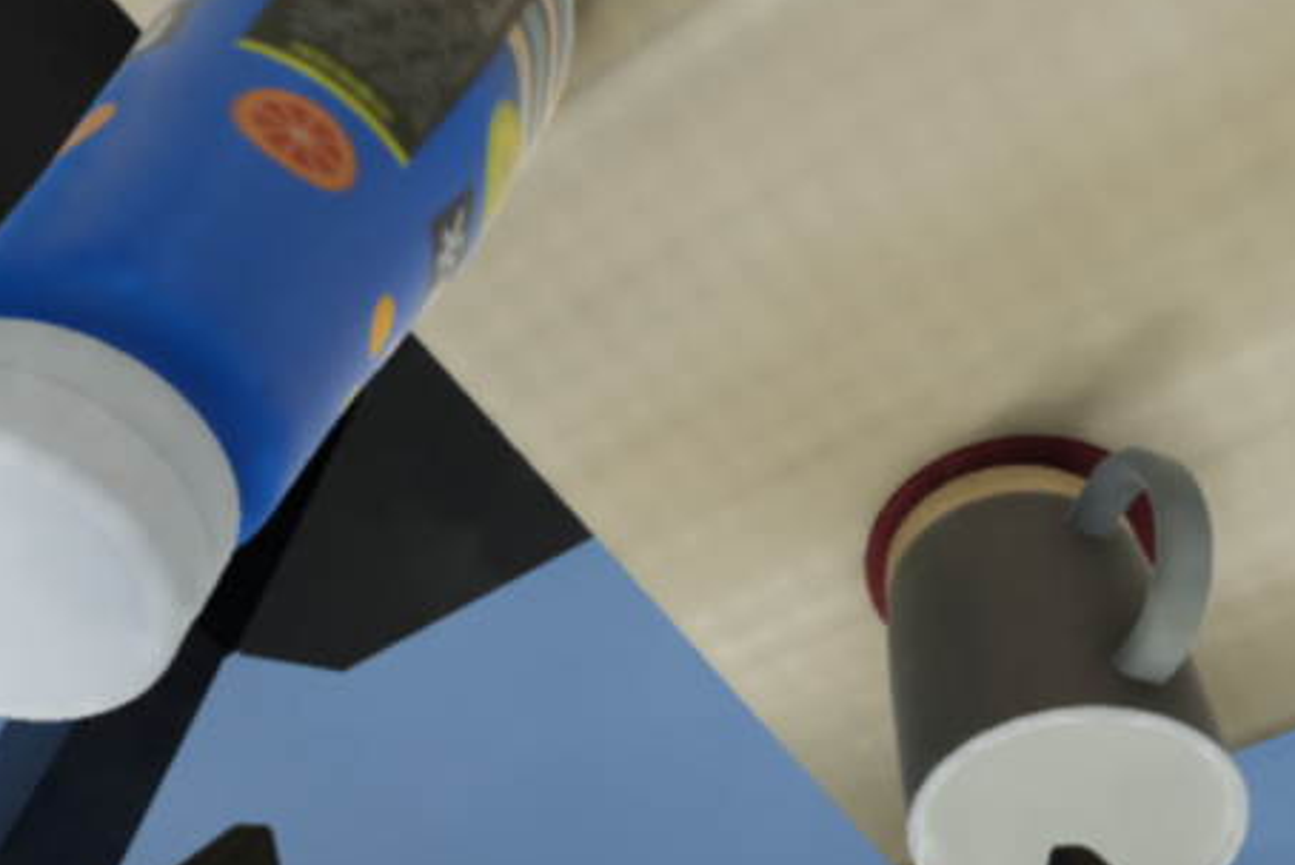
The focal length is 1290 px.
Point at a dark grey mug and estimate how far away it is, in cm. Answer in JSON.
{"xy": [1073, 660], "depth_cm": 29.5}
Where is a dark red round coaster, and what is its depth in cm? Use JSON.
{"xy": [911, 495], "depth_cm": 37.6}
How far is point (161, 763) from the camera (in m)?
0.549
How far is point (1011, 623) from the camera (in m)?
0.310
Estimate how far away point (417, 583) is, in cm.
103.9
